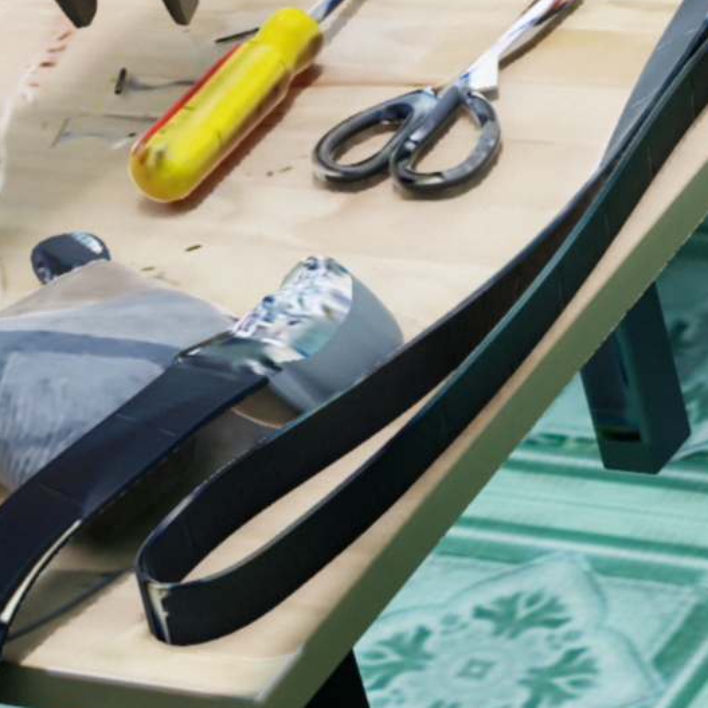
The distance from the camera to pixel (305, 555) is 1.58 m.
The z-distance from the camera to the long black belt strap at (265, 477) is 1.62 m.
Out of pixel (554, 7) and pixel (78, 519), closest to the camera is pixel (78, 519).
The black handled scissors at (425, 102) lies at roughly 1.82 m from the camera.
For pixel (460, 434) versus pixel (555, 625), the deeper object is pixel (555, 625).
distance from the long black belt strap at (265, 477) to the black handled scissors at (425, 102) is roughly 0.24 m
